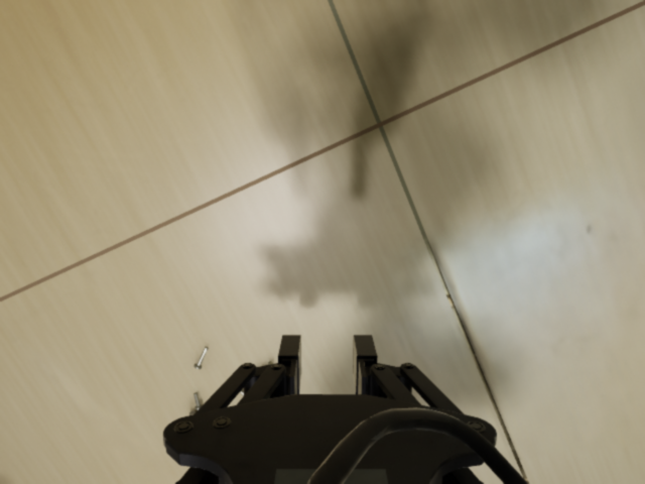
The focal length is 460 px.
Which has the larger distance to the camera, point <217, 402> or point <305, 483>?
Point <217, 402>
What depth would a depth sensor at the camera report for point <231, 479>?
4.2 inches
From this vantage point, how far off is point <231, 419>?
5.1 inches
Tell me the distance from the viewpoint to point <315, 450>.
4.6 inches
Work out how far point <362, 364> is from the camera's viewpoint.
6.7 inches
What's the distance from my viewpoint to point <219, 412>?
5.2 inches
